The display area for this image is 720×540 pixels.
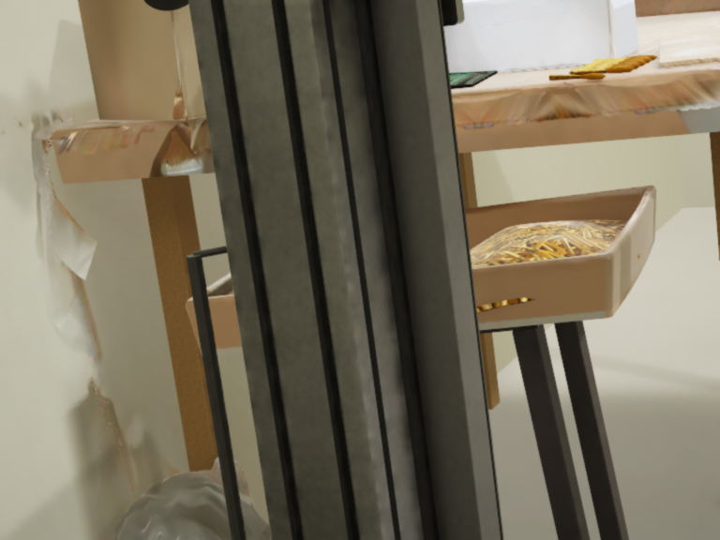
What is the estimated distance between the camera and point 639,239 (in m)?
1.44

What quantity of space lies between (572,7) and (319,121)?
35.90 inches

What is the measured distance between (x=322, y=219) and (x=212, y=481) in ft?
3.50

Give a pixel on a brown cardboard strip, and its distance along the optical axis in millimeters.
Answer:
[694,41], 1731 millimeters

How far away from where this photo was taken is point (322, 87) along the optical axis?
0.82m

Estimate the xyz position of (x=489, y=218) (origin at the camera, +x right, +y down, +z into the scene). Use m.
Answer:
(0.148, -0.058, 1.647)

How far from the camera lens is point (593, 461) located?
62.71 inches

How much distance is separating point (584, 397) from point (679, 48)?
0.43 metres

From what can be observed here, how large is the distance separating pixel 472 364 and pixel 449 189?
0.381 feet

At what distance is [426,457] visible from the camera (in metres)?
0.94

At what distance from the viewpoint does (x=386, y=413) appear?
2.918ft

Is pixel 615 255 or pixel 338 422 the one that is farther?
pixel 615 255

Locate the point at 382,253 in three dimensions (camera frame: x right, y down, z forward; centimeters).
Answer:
(1.4, -1.0, 88.8)

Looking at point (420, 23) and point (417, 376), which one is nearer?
point (420, 23)

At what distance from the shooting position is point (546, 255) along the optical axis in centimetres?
140.4

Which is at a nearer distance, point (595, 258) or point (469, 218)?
point (595, 258)

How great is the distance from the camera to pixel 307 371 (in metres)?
0.87

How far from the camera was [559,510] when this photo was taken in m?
1.43
